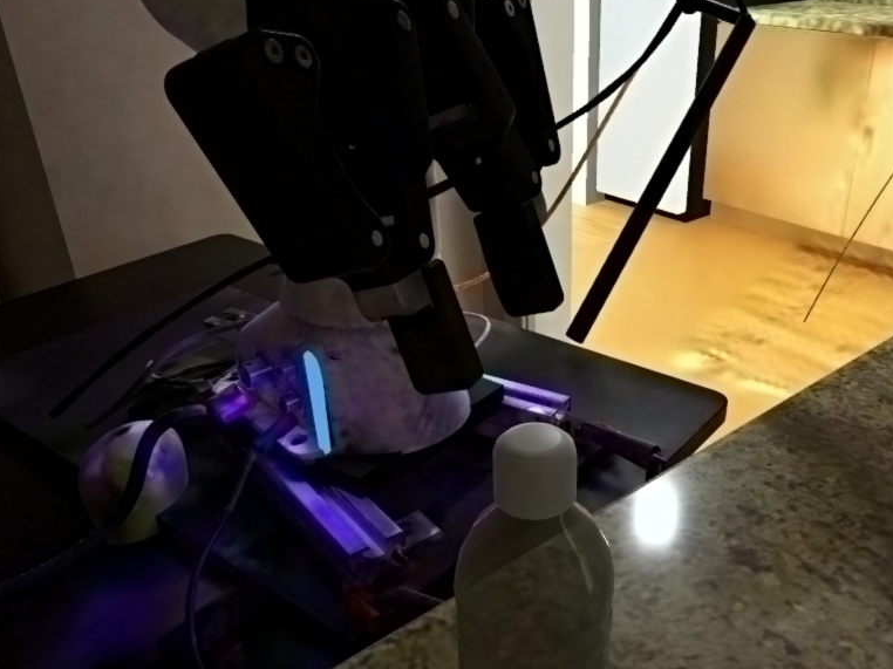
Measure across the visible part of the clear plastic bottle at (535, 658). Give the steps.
Physical span: about 5.7 cm
Edge pixels: (458, 658), (610, 658)
Apparent span = 610 - 458 = 152 px
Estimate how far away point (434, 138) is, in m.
0.274
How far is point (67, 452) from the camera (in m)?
0.750
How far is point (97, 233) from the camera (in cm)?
123.0
